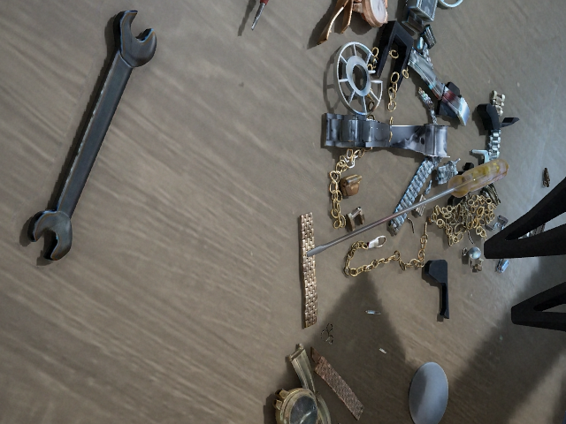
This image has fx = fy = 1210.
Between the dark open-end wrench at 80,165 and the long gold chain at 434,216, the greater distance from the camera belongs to the long gold chain.
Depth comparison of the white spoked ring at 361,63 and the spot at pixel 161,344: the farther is the white spoked ring at 361,63.
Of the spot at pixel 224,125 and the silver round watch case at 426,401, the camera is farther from the silver round watch case at 426,401.
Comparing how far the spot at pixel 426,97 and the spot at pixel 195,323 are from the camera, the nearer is the spot at pixel 195,323.
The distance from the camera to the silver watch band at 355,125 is 0.725 meters.
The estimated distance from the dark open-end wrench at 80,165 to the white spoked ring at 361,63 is 0.223 meters.
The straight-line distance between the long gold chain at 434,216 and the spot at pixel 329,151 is 0.115 meters.
